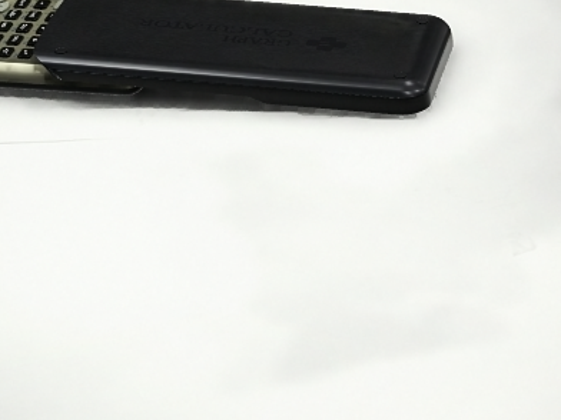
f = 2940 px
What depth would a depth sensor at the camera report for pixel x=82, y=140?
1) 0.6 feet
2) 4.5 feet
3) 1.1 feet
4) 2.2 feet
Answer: 2)
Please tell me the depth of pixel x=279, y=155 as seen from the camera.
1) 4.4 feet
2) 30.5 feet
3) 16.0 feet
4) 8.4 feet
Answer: 1)
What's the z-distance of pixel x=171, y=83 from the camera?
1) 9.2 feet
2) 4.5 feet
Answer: 2)
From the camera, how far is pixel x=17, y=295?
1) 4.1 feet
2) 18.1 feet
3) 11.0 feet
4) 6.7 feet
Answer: 1)
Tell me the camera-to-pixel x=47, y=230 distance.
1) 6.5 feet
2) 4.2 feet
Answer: 2)
